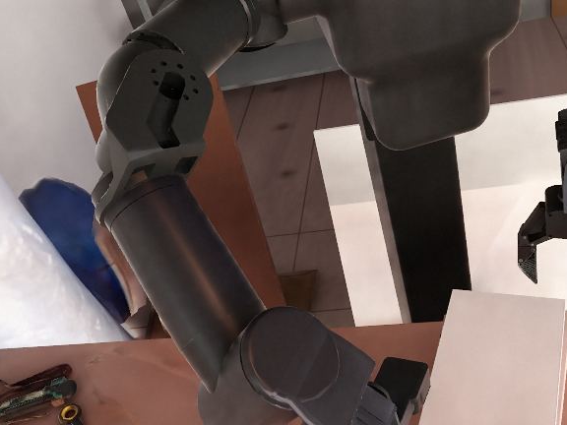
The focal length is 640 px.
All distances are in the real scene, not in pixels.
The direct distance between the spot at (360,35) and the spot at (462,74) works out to 18 cm.
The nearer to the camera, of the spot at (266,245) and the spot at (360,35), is the spot at (360,35).
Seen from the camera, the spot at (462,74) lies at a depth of 88 cm.
